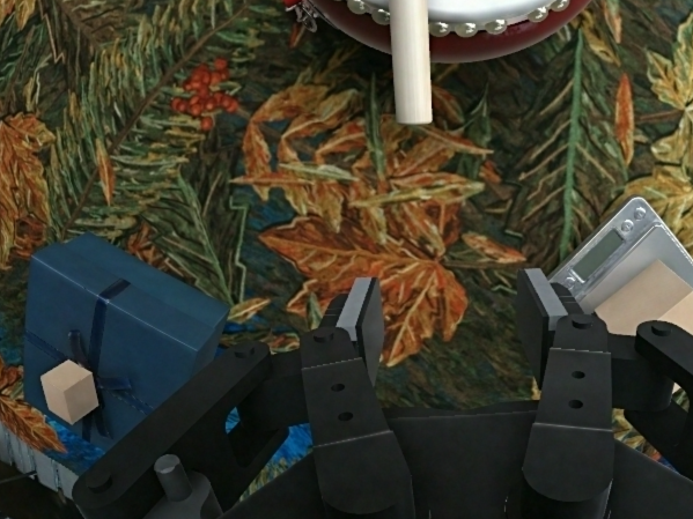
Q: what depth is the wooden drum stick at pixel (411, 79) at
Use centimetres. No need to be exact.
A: Approx. 19 cm
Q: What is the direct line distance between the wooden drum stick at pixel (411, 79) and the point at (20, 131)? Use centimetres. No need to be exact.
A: Approx. 37 cm
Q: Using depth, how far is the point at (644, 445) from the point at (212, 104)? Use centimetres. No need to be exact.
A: Approx. 46 cm
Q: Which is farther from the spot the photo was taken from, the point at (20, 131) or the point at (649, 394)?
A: The point at (20, 131)
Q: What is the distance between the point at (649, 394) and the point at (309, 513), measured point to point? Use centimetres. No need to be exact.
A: Approx. 8 cm
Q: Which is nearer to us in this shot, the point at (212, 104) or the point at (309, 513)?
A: The point at (309, 513)
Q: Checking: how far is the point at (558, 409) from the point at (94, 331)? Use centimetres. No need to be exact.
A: Approx. 34 cm
